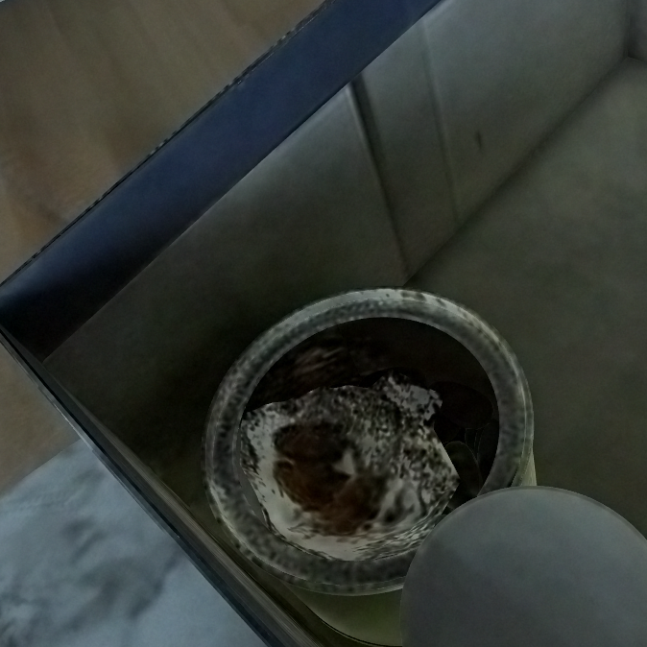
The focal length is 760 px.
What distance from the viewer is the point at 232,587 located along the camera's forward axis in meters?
0.123

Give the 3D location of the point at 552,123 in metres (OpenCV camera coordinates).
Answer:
(0.094, -0.082, 0.313)

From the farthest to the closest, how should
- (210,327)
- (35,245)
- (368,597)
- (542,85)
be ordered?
(35,245) → (542,85) → (210,327) → (368,597)

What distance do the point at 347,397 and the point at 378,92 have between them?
9.2 centimetres

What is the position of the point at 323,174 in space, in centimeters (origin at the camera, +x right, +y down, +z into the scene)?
(0.0, -4.5, 23.2)

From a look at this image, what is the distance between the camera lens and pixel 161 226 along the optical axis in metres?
0.198

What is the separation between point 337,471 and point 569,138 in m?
0.181

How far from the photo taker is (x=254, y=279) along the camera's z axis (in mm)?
232

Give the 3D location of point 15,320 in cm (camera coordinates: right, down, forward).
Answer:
(-7.1, -0.1, 18.0)

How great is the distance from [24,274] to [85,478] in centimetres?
12.7

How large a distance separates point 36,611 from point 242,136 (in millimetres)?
171

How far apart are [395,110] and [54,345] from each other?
12.5cm

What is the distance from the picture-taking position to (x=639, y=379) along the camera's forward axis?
0.243 meters

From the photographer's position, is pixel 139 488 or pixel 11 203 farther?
pixel 11 203

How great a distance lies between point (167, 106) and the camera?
171.0 cm

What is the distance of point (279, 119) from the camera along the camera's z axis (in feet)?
0.689

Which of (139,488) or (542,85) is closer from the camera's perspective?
(139,488)

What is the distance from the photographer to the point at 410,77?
0.787ft

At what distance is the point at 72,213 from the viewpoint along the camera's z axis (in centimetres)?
158.2

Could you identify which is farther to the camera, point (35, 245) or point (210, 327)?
point (35, 245)

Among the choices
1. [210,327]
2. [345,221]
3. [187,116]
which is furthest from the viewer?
[187,116]

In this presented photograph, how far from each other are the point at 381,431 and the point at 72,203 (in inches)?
59.43

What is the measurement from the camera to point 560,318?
26.5cm
